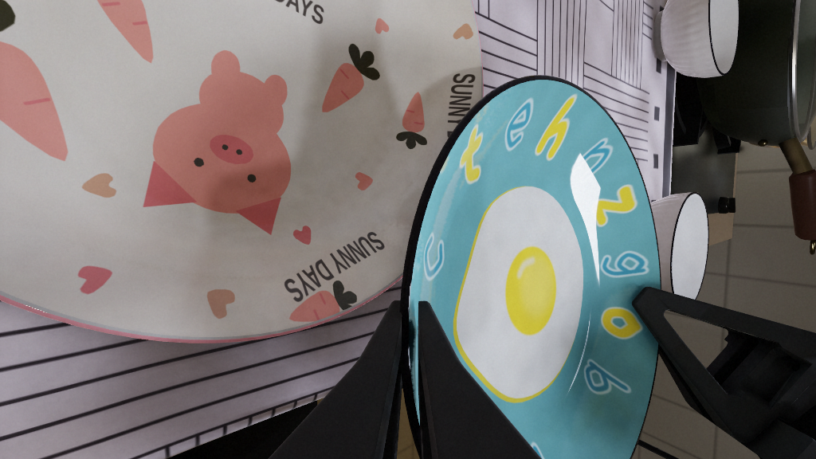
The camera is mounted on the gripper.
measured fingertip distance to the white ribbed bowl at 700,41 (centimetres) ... 42.8
